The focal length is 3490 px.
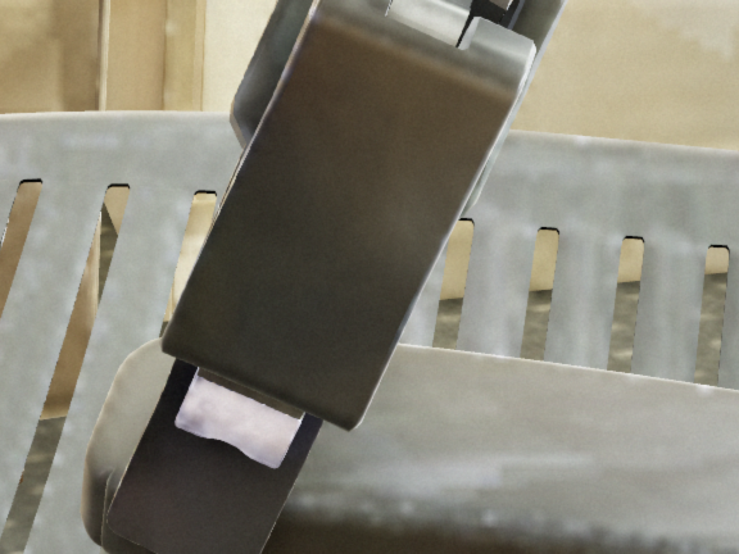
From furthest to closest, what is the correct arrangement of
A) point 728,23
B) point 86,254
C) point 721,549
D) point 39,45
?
point 728,23, point 39,45, point 86,254, point 721,549

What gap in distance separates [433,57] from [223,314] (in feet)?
0.149

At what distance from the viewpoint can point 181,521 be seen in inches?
18.99

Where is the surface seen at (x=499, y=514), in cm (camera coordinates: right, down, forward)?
(1.9, 3.5, 51.0)

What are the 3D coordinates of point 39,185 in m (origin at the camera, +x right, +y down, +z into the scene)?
(-0.147, -0.041, 1.556)

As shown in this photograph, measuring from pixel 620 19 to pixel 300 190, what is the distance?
4.469 ft

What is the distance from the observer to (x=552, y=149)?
1.054 meters

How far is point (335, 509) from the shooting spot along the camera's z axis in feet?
1.678

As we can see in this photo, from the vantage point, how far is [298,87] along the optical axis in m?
0.417

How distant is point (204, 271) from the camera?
1.416ft

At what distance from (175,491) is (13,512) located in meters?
1.218

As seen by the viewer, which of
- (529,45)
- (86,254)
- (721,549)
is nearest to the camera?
(529,45)

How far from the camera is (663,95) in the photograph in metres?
1.806

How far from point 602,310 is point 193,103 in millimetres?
755

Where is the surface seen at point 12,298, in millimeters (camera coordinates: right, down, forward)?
(-101, 6, 989)

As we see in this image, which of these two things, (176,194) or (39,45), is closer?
(176,194)

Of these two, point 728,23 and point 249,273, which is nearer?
point 249,273

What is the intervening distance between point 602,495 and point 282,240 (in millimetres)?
105

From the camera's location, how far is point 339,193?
423mm

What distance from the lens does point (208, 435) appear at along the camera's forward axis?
46.2 centimetres

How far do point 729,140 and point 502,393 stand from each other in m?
1.309

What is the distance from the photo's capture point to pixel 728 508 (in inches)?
20.29

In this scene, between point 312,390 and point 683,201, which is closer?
point 312,390
